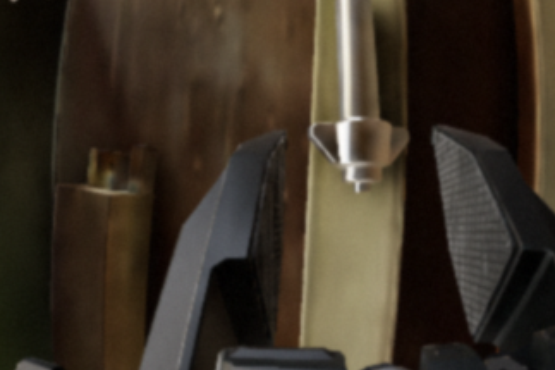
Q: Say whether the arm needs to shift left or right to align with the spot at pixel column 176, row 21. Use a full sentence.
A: In the photo, the spot at pixel column 176, row 21 is found to the left of the gripper.
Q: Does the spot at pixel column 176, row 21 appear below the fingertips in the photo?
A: No.
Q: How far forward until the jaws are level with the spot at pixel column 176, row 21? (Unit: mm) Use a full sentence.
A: The along-axis distance from the fingertips to the spot at pixel column 176, row 21 works out to 121 millimetres.
